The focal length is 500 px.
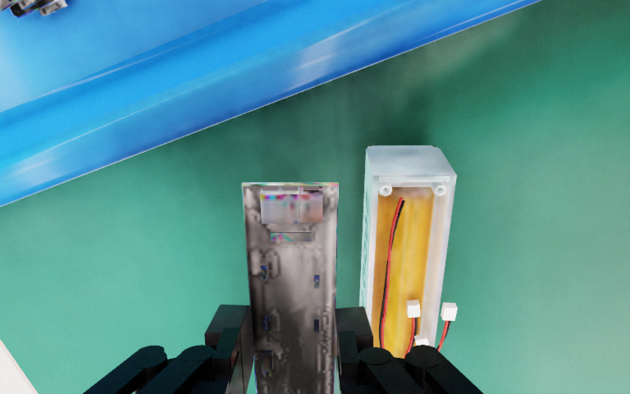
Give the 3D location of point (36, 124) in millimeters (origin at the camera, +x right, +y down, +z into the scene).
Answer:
(-88, -23, 158)

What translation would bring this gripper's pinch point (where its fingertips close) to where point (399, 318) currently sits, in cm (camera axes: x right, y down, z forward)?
(3.6, 0.7, 4.4)

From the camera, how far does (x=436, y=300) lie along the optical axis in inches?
6.83

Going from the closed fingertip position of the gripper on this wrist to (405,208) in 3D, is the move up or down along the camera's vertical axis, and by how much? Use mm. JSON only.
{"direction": "up", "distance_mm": 33}

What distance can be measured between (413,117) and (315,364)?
9.7cm

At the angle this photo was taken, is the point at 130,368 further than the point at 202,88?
No

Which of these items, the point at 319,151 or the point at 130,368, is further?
the point at 319,151

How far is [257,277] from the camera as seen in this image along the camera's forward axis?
0.421ft

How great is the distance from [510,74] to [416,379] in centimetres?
12.3

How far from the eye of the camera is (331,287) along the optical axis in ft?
0.426

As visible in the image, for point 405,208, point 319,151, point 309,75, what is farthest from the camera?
point 319,151

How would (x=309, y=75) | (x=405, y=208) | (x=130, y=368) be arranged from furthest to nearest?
(x=405, y=208) > (x=309, y=75) > (x=130, y=368)

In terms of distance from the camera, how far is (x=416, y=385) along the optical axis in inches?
3.75

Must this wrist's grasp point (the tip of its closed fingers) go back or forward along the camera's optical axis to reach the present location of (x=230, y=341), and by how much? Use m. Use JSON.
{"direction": "back", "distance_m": 0.026}

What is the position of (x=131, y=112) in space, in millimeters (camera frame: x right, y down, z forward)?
(-52, -24, 141)

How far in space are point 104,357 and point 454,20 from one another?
0.215m

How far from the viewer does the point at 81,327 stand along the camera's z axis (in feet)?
0.761

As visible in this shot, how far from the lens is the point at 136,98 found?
145 millimetres

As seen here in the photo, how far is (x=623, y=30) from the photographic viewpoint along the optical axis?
0.173 metres

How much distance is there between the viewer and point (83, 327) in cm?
23.2

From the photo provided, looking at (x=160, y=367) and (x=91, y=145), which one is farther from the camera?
(x=91, y=145)

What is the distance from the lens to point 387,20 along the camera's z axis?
0.423 ft

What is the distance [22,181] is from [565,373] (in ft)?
0.815

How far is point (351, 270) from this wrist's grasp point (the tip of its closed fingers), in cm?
8.4

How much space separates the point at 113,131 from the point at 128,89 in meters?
0.017

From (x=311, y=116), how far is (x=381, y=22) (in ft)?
0.205

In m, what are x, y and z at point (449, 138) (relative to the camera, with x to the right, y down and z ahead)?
(0.051, -0.022, 0.191)
